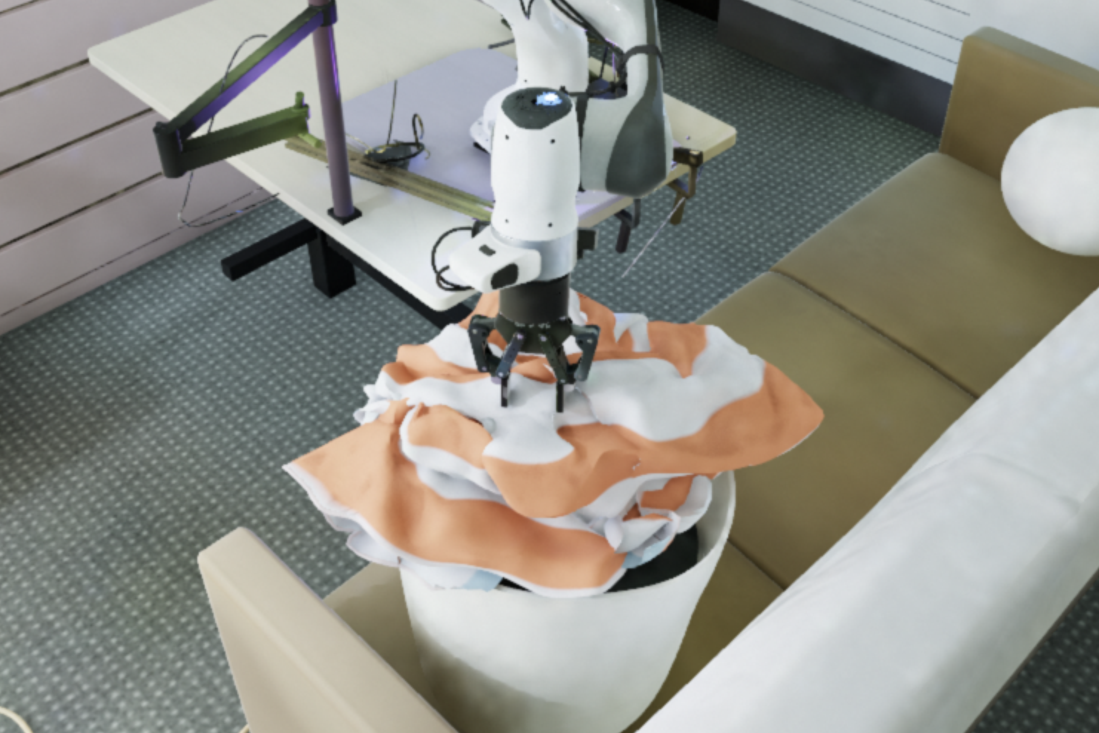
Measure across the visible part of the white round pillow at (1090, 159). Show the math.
Physical span ≈ 27.5 cm
Edges: (1090, 106), (1090, 254)
Span in pixels = 254 - 106 = 148 px
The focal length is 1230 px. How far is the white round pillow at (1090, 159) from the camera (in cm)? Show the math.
Distance = focal length * physical span / span in pixels = 1230 * 27.5 / 148 = 228.5 cm
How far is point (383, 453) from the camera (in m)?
1.357
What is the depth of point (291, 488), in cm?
249.6
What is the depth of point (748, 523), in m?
1.901
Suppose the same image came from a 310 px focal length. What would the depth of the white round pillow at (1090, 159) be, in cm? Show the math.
Distance = focal length * physical span / span in pixels = 310 * 27.5 / 148 = 57.6 cm
